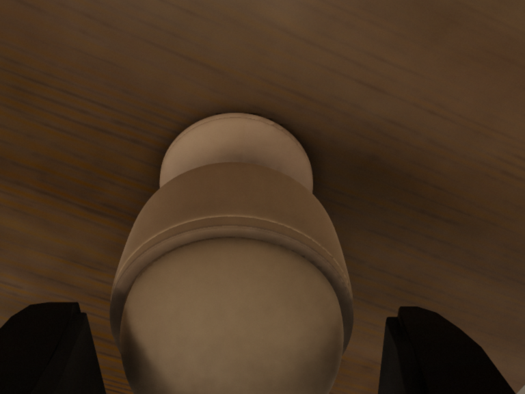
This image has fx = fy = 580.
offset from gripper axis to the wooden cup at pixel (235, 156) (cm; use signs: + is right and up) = (-0.3, 1.3)
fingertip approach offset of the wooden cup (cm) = 4.9
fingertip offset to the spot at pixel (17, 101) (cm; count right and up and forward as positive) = (-5.8, 2.3, 5.9)
